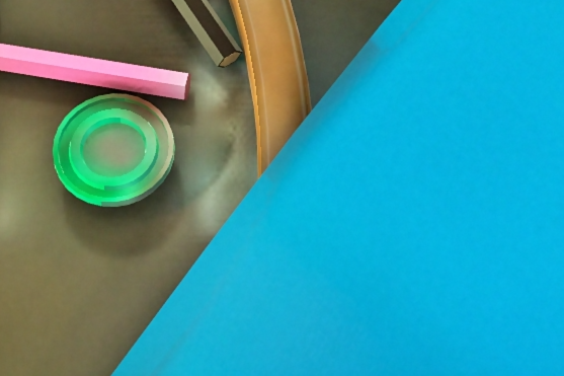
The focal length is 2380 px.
distance from the green disc at 127,135 to the pink pencil at 14,58?

~3.8 centimeters

What's the distance from my viewpoint to the green disc at 127,135?

Its depth is about 60.6 centimeters.

Am I right that the green disc at 127,135 is wider than 1 centimeter?

yes

